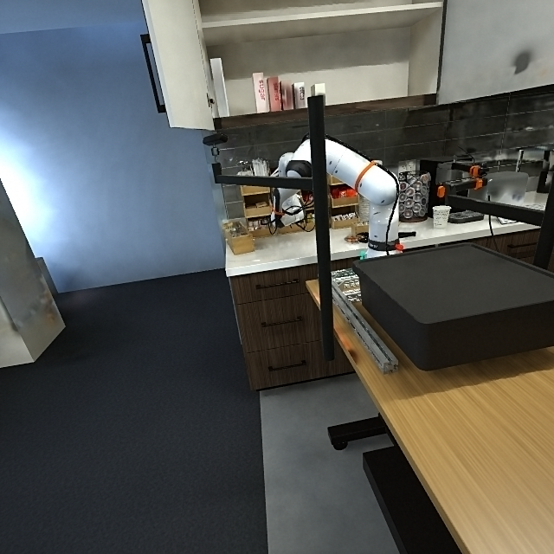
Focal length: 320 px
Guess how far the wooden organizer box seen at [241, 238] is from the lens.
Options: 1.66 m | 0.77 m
1.66 m
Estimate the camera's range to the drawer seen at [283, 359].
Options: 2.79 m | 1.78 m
1.78 m
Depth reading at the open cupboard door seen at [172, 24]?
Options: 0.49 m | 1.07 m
1.07 m
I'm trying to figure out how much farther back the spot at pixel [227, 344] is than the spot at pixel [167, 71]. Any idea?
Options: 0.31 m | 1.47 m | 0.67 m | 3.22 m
1.47 m
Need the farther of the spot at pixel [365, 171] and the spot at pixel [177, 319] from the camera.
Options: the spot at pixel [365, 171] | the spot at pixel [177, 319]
the spot at pixel [177, 319]
